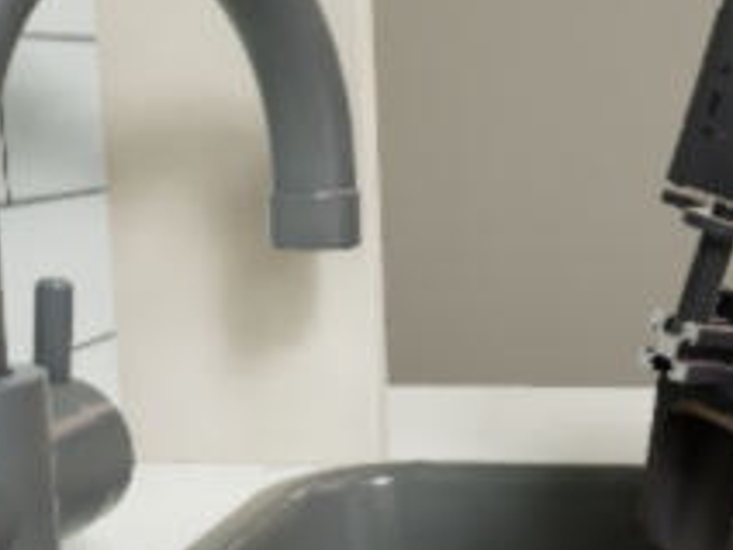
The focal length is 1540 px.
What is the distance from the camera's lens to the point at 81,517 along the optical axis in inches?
11.44

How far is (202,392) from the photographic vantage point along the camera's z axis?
403 mm

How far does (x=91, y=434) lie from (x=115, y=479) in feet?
0.039

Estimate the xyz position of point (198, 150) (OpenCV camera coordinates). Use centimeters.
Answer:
(-4.1, -3.1, 39.4)

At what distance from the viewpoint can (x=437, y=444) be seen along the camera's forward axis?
1.360 feet

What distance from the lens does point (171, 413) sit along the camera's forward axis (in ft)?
1.331

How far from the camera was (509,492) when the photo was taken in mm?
364

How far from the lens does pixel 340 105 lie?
0.349 meters

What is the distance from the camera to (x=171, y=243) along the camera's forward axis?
40.0cm

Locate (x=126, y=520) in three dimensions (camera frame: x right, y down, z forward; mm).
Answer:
(-54, 56, 355)

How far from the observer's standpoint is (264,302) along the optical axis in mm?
395
